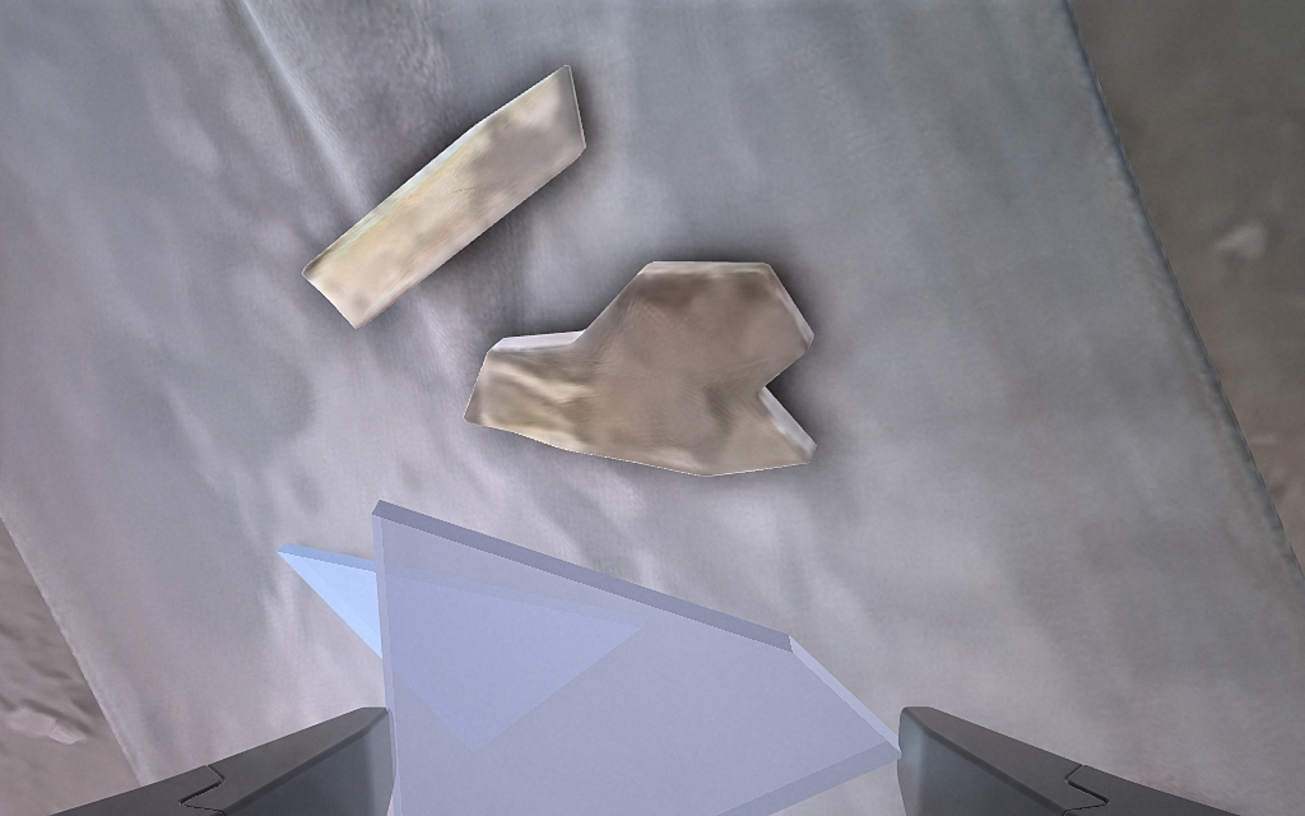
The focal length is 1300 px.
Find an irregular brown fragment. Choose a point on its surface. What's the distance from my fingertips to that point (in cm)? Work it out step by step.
Where the fingertips would meet: at (660, 731), depth ~ 17.4 cm
Irregular brown fragment: at (674, 330), depth ~ 20.4 cm
Ahead = object depth - fingertip depth = 20.4 - 17.4 = 3.0 cm
Right of the fingertips ~ 0.2 cm
Down from the fingertips ~ -5.5 cm
Straight-line distance = sqrt(ahead**2 + right**2 + down**2) = sqrt(3.0**2 + 0.2**2 + (-5.5)**2) = 6.3 cm
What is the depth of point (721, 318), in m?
0.201
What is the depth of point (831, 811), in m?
0.240
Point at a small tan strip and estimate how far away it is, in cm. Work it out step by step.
Position in the image: (445, 203)
Opposite edges: (327, 298), (577, 102)
Apparent span = sqrt((577 - 327)**2 + (298 - 102)**2) = 318 px
Physical span ~ 5.4 cm
Distance = focal length * physical span / apparent span = 1300 * 5.4 / 318 = 22.1 cm
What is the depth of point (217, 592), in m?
0.269
